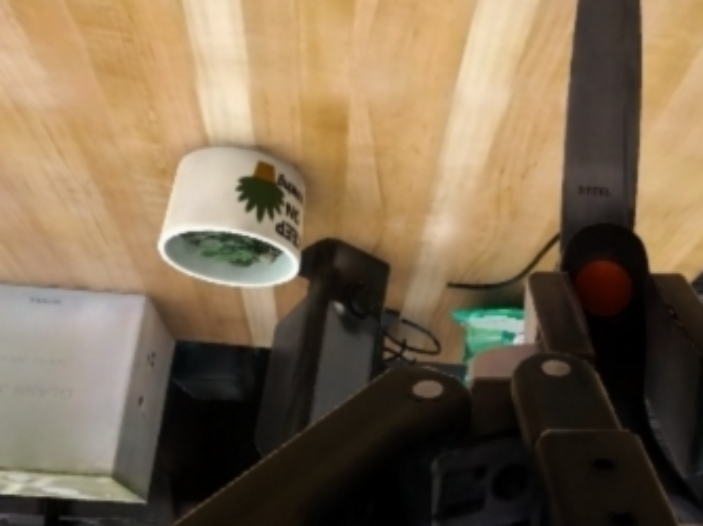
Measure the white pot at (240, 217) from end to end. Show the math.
Physical span ~ 7.6 cm
Endpoints: (170, 199), (302, 232)
Span in pixels = sqrt((302 - 170)**2 + (232 - 199)**2) = 136 px
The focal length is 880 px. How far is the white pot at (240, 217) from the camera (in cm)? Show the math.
Distance = focal length * physical span / span in pixels = 880 * 7.6 / 136 = 49.2 cm
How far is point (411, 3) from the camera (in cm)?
38.4
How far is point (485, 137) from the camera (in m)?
0.481
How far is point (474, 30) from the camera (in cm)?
39.9
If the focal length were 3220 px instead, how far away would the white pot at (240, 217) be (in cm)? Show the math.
Distance = focal length * physical span / span in pixels = 3220 * 7.6 / 136 = 179.9 cm
